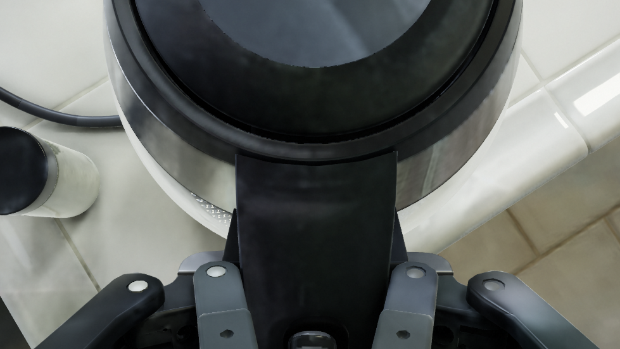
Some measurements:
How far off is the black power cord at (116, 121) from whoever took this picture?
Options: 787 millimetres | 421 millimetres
421 millimetres
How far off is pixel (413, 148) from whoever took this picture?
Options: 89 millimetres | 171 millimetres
171 millimetres
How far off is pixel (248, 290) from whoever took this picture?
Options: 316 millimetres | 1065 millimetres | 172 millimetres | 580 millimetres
172 millimetres
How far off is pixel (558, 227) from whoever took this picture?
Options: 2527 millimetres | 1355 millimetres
1355 millimetres
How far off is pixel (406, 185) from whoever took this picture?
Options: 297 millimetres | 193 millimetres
193 millimetres
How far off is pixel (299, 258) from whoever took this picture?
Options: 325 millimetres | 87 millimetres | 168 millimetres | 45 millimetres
168 millimetres
